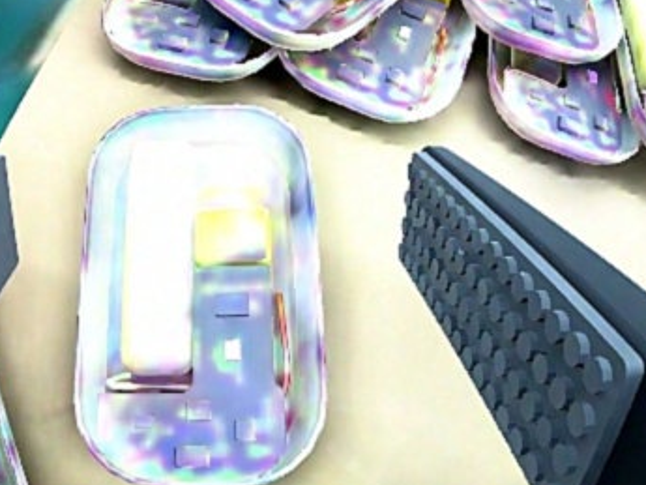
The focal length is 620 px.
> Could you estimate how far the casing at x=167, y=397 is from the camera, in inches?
4.6in.
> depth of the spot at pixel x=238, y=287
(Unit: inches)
5.0in.
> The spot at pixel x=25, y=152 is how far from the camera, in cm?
14.5cm.
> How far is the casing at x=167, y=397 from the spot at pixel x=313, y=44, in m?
0.086m.
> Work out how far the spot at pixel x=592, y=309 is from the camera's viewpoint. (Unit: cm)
5.4cm.
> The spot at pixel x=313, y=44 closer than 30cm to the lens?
Yes.
